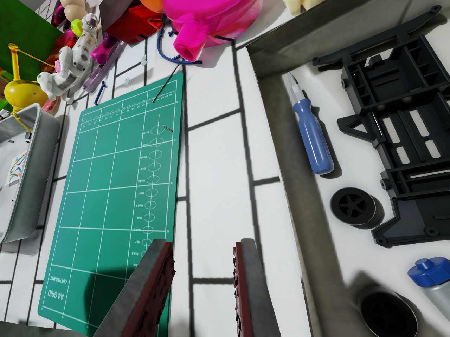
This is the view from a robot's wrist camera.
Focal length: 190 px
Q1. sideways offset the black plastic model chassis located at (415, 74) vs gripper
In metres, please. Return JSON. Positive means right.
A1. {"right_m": 0.134}

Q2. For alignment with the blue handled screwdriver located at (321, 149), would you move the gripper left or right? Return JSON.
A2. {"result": "right"}

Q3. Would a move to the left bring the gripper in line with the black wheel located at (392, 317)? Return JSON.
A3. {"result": false}

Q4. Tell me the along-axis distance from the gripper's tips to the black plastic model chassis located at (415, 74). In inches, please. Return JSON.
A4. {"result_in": 2.8}

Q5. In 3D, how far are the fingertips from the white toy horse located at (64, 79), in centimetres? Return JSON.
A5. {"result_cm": 43.2}

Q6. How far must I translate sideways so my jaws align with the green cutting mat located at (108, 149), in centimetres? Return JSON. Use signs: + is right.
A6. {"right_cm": -15.9}

